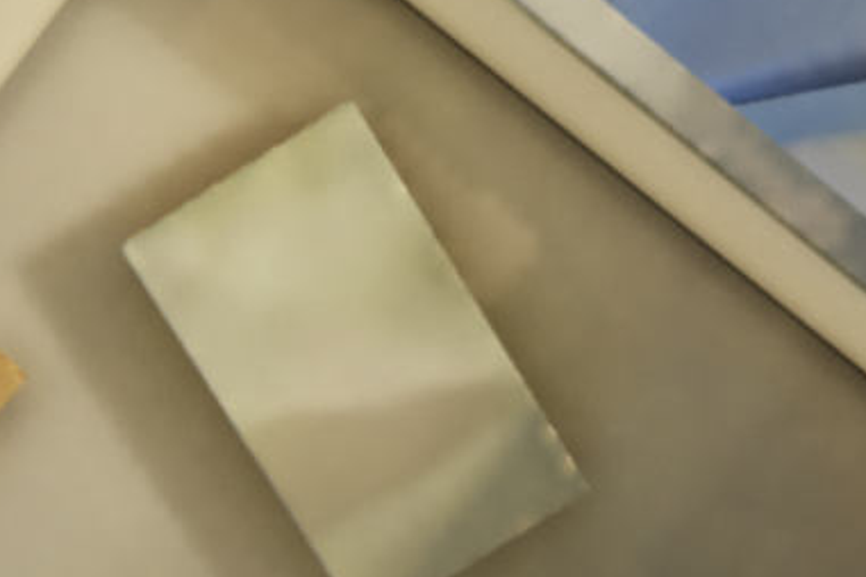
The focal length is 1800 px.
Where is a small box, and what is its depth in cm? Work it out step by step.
Position in the image: (396, 405)
Opposite edges: (235, 172), (477, 559)
Apparent size = √((477 - 235)² + (559 - 172)²) = 456 px
Physical size ≈ 9.5 cm
Distance from the camera = focal length · physical size / apparent size = 1800 · 9.5 / 456 = 37.5 cm
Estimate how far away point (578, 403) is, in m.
0.407
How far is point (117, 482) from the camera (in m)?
0.406
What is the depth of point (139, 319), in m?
0.402
